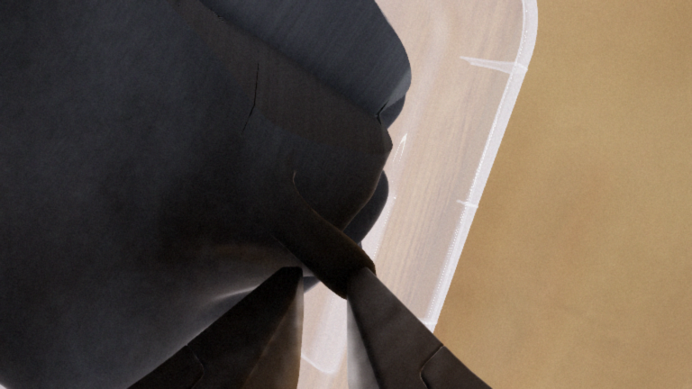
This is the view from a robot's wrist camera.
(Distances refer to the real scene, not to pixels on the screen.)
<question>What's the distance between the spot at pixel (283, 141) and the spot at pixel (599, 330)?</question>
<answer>278 mm</answer>
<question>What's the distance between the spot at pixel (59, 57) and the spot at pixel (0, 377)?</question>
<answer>73 mm</answer>
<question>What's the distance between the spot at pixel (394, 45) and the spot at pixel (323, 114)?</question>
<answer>28 mm</answer>
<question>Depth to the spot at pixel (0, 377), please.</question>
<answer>118 mm</answer>
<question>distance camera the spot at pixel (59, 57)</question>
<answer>99 mm</answer>
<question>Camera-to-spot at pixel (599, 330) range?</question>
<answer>309 mm</answer>
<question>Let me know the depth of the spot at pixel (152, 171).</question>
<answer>105 mm</answer>
